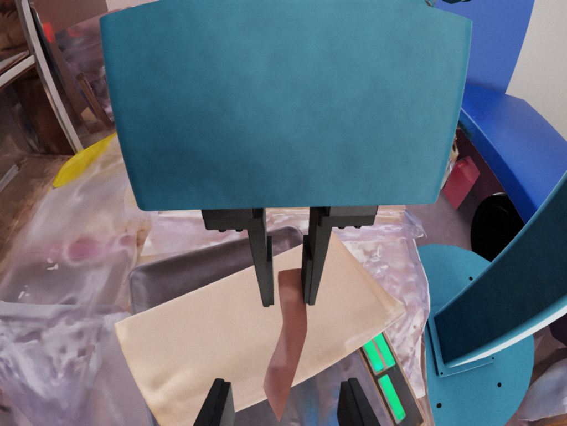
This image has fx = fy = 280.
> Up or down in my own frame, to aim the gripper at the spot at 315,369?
For pointing at the spot at 315,369, the required vertical shift in the gripper frame is down.
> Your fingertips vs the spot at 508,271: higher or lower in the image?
The fingertips are lower in the image.
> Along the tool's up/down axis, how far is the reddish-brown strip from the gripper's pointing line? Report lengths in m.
0.009 meters up relative to the gripper axis.
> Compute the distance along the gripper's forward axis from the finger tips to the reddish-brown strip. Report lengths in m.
0.056 meters or so.
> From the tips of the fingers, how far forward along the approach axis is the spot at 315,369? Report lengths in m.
Still 0.089 meters.
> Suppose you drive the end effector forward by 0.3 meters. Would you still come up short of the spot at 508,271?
no
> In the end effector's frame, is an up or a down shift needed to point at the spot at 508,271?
In the gripper frame, the vertical direction toward the spot at 508,271 is down.
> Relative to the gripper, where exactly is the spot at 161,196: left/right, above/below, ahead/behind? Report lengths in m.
Approximately 0.052 meters left, 0.090 meters up and 0.011 meters forward.
